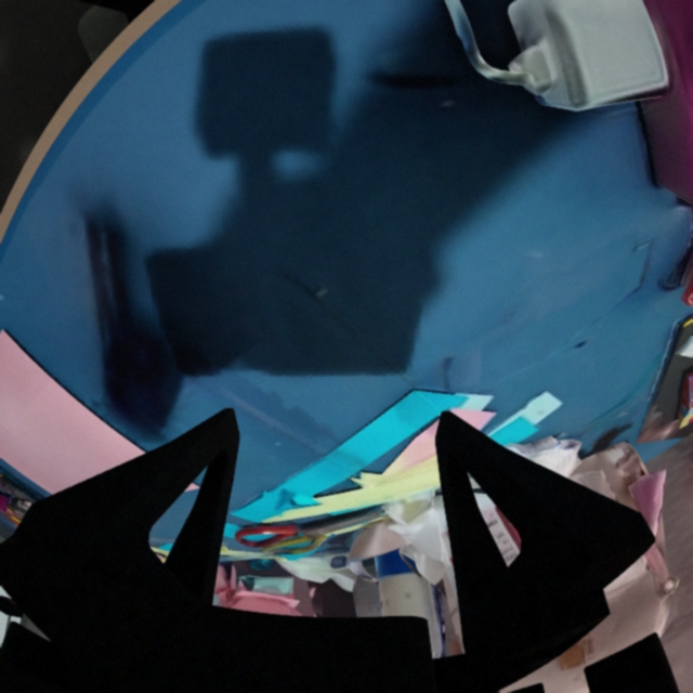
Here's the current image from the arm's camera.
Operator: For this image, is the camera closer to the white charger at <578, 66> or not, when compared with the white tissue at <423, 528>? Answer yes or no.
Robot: Yes
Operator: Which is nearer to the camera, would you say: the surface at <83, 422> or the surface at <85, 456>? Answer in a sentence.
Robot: For the surface at <83, 422> versus the surface at <85, 456>, closer to the camera is the surface at <83, 422>.
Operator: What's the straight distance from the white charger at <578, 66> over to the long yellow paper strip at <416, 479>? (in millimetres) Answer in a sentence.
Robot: The long yellow paper strip at <416, 479> lies at a distance from the white charger at <578, 66> of about 281 millimeters.
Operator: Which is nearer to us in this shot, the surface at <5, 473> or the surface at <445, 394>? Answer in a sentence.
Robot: The nearer to the camera, of the surface at <5, 473> and the surface at <445, 394>, is the surface at <445, 394>.
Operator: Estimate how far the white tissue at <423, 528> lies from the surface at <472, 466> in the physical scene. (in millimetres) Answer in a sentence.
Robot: The vector from the surface at <472, 466> to the white tissue at <423, 528> has a length of 234 millimeters.
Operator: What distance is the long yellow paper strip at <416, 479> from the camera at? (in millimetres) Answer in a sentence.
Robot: In camera coordinates, the long yellow paper strip at <416, 479> has a depth of 262 millimeters.
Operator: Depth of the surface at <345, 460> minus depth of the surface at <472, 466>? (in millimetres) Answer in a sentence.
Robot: Relative to the camera, the surface at <345, 460> is deeper than the surface at <472, 466> by 158 millimeters.
